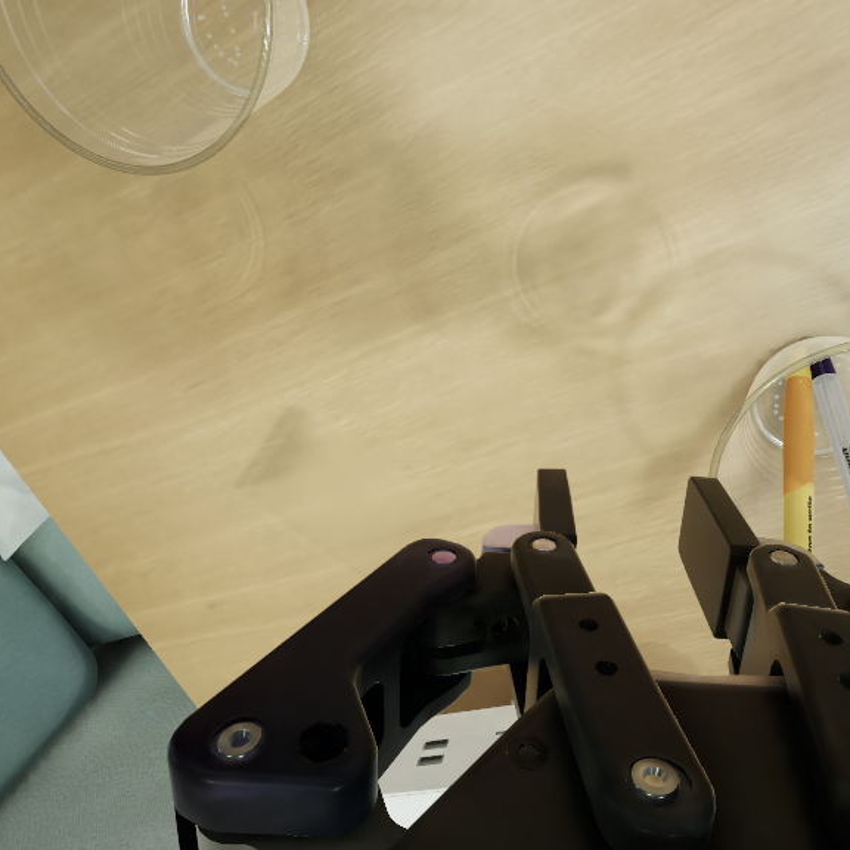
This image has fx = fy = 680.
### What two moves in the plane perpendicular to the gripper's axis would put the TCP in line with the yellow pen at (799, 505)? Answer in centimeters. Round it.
right by 7 cm, then down by 3 cm

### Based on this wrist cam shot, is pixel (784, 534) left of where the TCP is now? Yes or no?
no

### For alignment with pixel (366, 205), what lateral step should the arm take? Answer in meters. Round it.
left by 0.09 m

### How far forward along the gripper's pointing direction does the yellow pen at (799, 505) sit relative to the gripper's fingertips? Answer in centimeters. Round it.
6 cm

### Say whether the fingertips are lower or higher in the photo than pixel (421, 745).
higher

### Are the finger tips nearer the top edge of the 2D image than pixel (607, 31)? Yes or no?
no

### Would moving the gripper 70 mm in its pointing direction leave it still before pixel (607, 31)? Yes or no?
yes

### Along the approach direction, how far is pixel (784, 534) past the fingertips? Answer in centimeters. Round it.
5 cm

